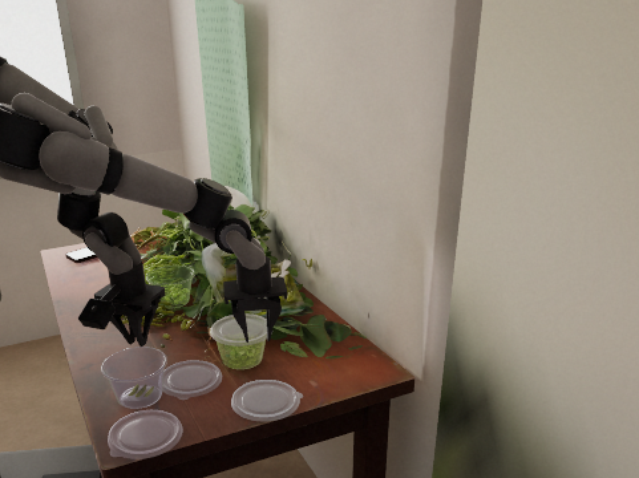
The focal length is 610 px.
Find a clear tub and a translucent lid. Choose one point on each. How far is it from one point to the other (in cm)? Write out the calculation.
Clear tub: pixel (144, 373), depth ≈ 115.1 cm
Translucent lid: pixel (246, 398), depth ≈ 108.8 cm
Offset across the image ≈ 19.5 cm
Depth offset = 115.1 - 108.8 = 6.3 cm
Straight-line distance = sqrt(offset across the image^2 + depth offset^2) = sqrt(19.5^2 + 6.3^2) = 20.5 cm
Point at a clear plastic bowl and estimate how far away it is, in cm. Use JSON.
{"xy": [172, 279], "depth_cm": 149.9}
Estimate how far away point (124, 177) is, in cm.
84.7
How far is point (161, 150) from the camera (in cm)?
248.0
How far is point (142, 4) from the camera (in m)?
2.24
